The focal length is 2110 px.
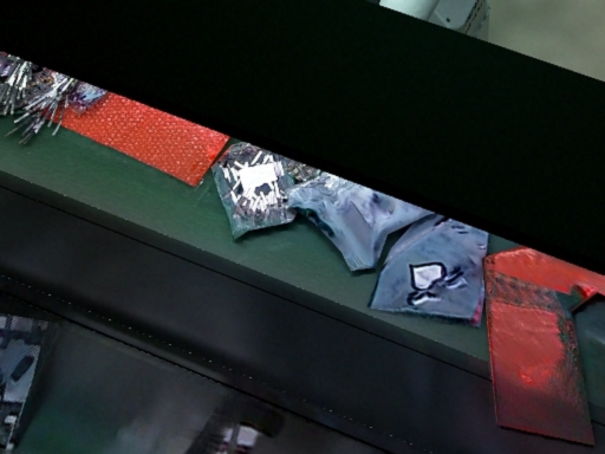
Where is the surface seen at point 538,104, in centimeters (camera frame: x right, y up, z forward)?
(35.1, 18.2, 313.6)

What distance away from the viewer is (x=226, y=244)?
4084mm

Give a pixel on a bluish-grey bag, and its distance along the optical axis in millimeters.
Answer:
(447, 270), 4006 millimeters

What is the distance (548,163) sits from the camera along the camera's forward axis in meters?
3.069

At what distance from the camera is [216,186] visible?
416.1 centimetres

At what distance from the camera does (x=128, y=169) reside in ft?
13.805

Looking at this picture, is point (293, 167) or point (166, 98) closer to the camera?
point (166, 98)

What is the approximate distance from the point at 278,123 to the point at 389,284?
3.004 feet

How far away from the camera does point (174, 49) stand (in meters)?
3.243

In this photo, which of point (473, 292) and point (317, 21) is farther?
point (473, 292)

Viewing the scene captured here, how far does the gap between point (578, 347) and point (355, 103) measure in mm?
948

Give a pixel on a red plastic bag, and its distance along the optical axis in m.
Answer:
[527,304], 3.943 m

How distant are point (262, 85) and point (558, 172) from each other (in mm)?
470

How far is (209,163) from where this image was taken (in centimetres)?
419.7

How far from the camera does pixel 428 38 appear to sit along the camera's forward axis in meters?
3.226

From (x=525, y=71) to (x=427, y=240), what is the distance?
920 millimetres

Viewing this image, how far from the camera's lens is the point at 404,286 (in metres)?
3.990

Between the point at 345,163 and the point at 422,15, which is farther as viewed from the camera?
the point at 422,15

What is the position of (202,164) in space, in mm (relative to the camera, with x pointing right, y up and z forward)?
(-199, 123, 4196)
